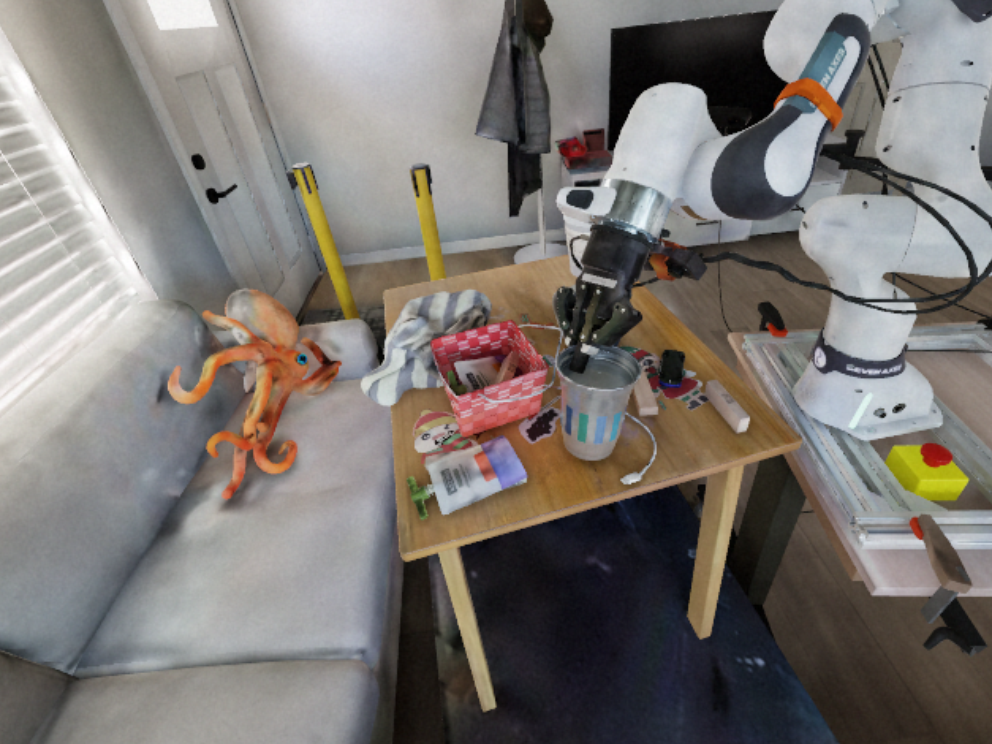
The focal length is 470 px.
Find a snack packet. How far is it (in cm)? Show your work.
Pixel: (453, 493)
Endpoints: (427, 493), (517, 457)
Size in the image = √((517 − 427)² + (493 − 457)²) = 97 px
Real size ≈ 11.4 cm
Distance = focal length × real size ÷ size in the image = 470 × 11.4 ÷ 97 = 55.2 cm
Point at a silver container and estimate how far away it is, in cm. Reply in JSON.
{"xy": [595, 415], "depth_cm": 54.0}
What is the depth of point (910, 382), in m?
0.79
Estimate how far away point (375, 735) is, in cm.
94.2
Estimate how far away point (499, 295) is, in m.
0.95
